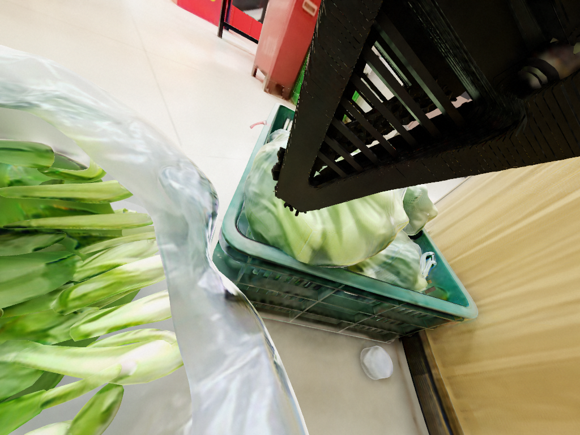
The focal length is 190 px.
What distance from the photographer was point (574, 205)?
0.263 meters

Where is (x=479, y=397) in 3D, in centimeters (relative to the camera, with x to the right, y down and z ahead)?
(26.5, 25.1, 25.8)

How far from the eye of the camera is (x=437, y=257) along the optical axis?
0.351 metres

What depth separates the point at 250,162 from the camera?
28.3cm

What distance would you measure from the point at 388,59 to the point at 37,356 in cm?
30.1

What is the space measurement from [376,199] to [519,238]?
0.299 m

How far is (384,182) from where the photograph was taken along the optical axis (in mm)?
57

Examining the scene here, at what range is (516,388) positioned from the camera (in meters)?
0.233

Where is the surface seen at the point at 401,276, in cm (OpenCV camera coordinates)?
(16.4, 8.6, 27.1)

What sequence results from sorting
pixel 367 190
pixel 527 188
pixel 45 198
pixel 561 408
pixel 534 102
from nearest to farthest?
1. pixel 534 102
2. pixel 367 190
3. pixel 45 198
4. pixel 561 408
5. pixel 527 188

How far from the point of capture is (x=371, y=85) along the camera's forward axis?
83 mm

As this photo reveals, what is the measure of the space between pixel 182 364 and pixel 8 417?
10.8cm

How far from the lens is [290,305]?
0.275 meters

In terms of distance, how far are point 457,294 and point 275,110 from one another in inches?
22.58

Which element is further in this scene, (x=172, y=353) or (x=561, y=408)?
(x=561, y=408)

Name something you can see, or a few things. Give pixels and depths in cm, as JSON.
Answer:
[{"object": "bok choy", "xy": [107, 284], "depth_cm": 18.5}]

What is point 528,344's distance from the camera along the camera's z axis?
23.8 centimetres

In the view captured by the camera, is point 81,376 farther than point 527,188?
No
